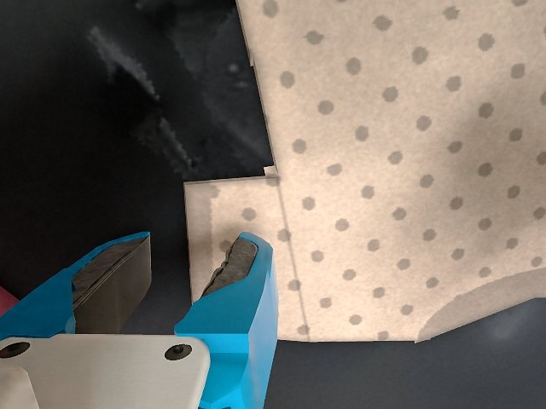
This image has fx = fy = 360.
* **the spot at <6, 322> depth from viewpoint:** 0.110m.
* **the spot at <62, 131> to the spot at <287, 152> straight line:** 0.122m.
* **deeper of the spot at <184, 151> and the spot at <249, 356>:** The spot at <184, 151>.
* **camera range to the spot at <62, 131>:** 0.201m.
